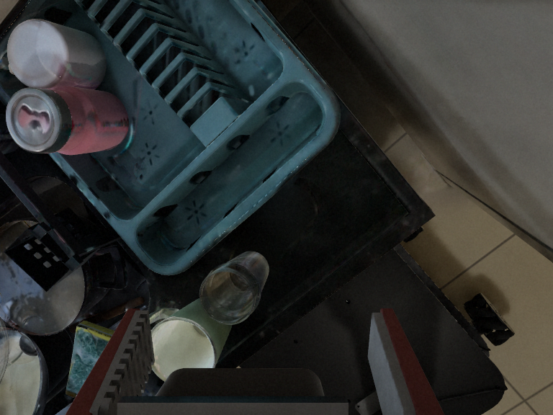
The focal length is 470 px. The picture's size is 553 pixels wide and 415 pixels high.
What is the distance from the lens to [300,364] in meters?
1.31

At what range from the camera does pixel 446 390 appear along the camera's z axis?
1.24 meters

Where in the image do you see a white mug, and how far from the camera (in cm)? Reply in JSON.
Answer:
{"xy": [46, 47], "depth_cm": 56.9}

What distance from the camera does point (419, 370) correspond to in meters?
0.12

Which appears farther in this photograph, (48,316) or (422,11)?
(48,316)

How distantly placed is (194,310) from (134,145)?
0.24 m

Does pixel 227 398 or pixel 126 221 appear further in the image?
pixel 126 221

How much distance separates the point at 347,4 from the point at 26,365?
787 millimetres

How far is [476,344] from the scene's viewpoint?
1204 millimetres

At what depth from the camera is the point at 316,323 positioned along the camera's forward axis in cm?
128.2

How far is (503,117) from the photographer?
286 millimetres

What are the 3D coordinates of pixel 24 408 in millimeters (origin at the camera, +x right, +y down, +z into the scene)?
(-425, 338, 797)

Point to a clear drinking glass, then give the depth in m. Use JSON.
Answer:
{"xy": [251, 269], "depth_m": 0.575}

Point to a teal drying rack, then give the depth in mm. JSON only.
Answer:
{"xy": [264, 75], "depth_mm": 609}

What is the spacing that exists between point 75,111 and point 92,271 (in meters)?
0.32

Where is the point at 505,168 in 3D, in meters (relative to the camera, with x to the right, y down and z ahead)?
(0.193, -0.033, 0.400)

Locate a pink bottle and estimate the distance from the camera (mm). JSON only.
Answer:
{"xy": [69, 127], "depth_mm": 539}

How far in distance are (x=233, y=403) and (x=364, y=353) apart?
50.81 inches

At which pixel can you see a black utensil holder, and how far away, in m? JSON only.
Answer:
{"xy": [26, 259], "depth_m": 0.589}

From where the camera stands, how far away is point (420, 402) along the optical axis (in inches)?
4.50

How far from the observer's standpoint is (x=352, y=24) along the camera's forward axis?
657 mm

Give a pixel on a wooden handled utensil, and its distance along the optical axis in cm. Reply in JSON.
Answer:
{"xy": [129, 305], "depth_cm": 86.8}

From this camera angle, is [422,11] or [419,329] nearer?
[422,11]
